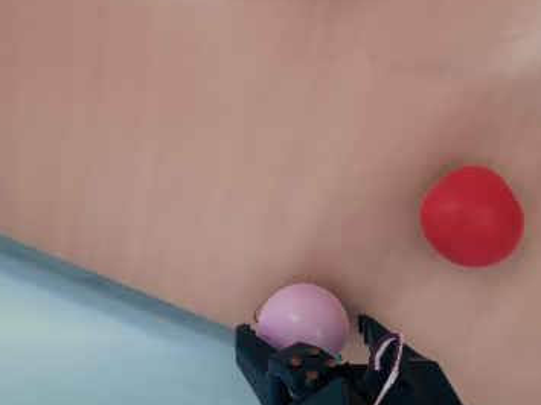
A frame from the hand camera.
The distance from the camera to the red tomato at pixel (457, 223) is 0.124m.
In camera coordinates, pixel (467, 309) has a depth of 0.180m.
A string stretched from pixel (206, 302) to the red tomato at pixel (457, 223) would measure 0.184m.
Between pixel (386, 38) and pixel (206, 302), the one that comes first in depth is pixel (386, 38).
